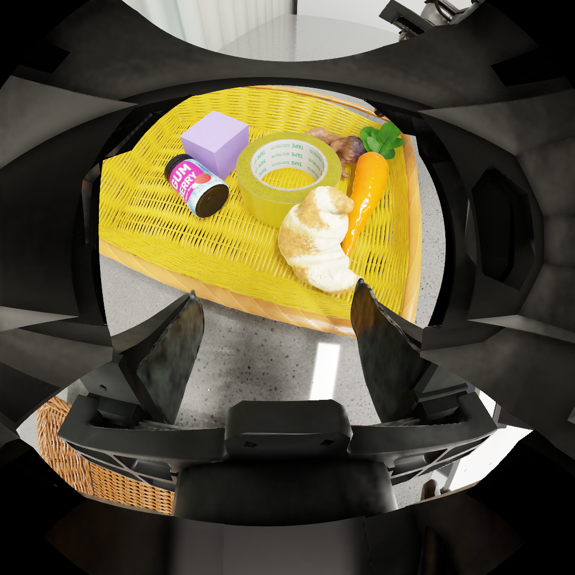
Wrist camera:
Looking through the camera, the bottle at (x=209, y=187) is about 21.2 centimetres away.
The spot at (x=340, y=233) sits 18.4 centimetres from the camera.
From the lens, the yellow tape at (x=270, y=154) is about 24.6 centimetres away.
